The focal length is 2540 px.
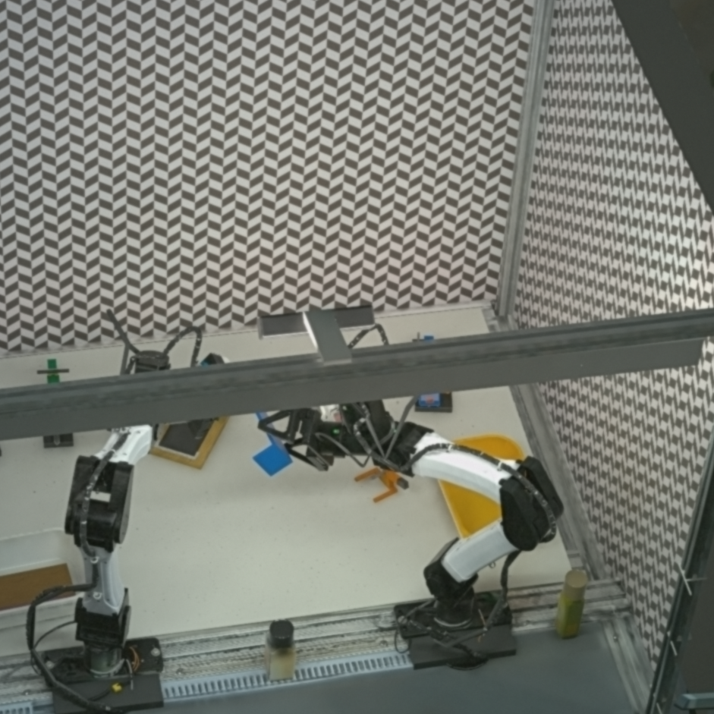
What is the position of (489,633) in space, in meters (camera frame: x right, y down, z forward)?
(0.227, 0.475, 4.362)

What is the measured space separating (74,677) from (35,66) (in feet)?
3.410

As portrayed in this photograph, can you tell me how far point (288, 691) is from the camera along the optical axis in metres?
4.274

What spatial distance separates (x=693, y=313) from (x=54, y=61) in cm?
132.4

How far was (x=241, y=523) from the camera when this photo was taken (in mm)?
4522

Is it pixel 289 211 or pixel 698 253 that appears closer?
pixel 698 253

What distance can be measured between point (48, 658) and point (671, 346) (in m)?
1.284

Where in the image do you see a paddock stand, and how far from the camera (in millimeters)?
(388, 479), 4584 millimeters

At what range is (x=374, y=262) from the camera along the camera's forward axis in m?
4.855

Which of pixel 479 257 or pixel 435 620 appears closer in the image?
pixel 435 620

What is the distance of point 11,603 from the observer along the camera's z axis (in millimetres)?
4337

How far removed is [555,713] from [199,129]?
1203 mm

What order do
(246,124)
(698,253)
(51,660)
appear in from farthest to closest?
(246,124) > (51,660) > (698,253)

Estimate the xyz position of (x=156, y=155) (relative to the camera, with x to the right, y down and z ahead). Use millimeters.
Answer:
(-358, -361, 4546)

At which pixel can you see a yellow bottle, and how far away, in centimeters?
(573,616), 433.9 centimeters

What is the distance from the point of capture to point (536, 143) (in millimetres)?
4676

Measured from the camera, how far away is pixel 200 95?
4.467 m

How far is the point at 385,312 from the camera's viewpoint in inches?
194.67

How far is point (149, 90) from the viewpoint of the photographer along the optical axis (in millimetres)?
4435
